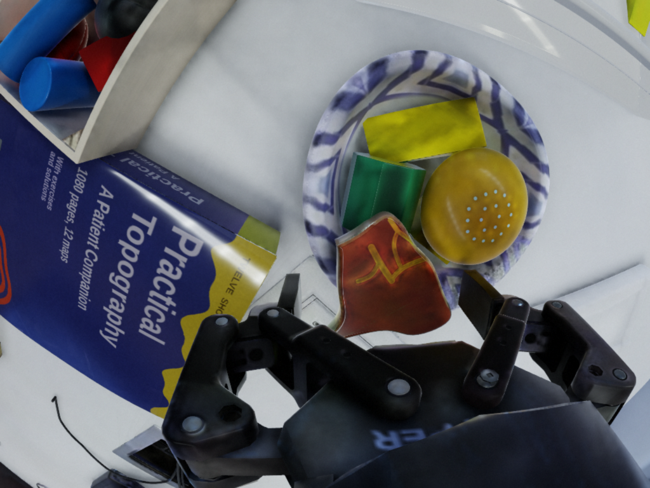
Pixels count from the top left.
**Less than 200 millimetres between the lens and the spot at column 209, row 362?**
yep

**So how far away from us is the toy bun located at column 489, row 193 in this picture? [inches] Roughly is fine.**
6

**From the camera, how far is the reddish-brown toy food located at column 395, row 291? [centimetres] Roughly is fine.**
16

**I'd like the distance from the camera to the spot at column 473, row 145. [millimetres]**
149

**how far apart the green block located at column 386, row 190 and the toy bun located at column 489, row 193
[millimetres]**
53

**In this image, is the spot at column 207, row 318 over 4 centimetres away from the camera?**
yep

